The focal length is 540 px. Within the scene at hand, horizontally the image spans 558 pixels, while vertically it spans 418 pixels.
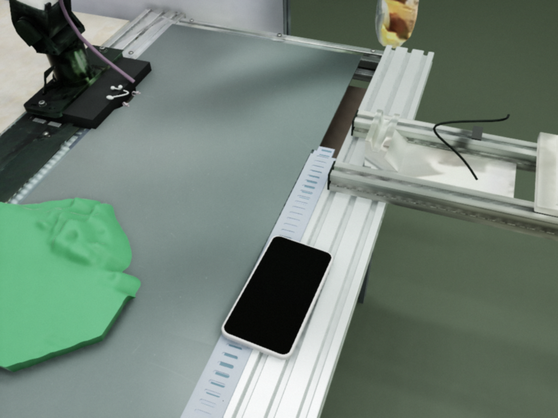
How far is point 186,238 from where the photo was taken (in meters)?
0.696

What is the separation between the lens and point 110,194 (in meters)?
0.754

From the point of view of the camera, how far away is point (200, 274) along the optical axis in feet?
2.152

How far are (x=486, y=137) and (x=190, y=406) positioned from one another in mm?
548

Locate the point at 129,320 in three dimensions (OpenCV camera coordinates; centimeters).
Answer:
(-16.9, 12.7, 61.3)

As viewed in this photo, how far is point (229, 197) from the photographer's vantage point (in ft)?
2.445

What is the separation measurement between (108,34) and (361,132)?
0.579 meters

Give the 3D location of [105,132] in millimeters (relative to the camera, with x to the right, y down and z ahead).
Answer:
(-273, -121, 850)

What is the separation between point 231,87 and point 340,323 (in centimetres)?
49.3

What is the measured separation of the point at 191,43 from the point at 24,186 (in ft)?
1.424

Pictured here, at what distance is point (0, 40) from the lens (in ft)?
3.516

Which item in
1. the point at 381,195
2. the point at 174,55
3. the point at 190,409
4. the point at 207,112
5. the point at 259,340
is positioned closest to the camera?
the point at 190,409

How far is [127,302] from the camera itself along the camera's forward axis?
62.9cm

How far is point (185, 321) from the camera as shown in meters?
0.610

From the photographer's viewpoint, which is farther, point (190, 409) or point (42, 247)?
point (42, 247)

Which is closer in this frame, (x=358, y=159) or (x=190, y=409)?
(x=190, y=409)

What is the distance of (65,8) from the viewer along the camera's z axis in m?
0.847
